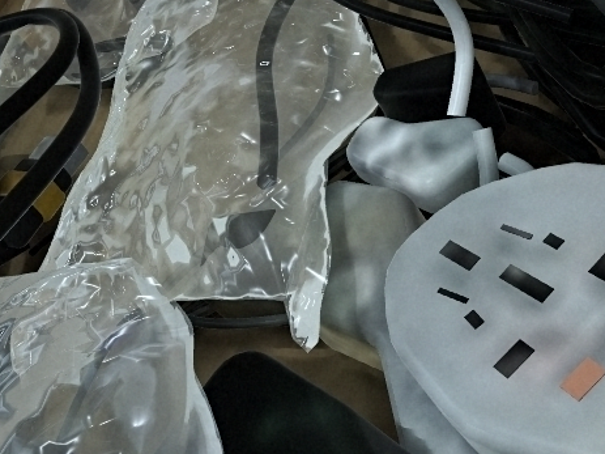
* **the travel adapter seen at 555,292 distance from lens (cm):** 14
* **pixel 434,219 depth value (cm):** 17
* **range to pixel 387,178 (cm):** 20
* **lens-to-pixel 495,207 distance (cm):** 16
